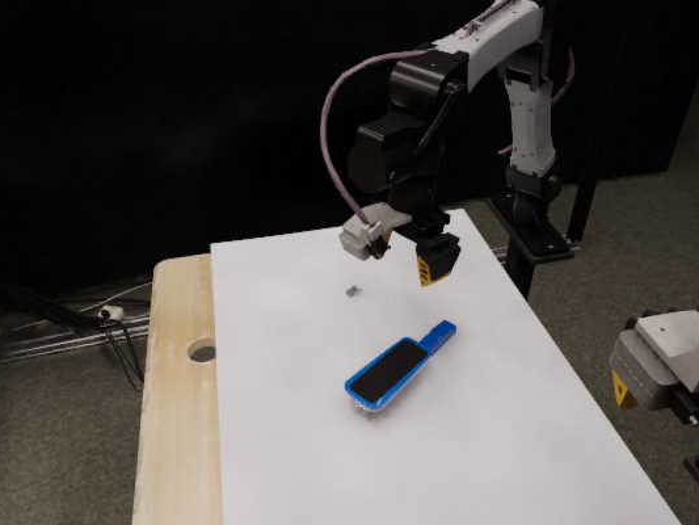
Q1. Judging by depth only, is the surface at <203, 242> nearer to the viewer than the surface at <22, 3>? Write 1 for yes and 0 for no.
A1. 0

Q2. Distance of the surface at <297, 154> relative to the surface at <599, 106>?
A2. ~0.97 m

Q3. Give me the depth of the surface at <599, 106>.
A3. ~1.84 m

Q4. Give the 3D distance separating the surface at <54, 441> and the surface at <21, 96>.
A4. ~0.89 m

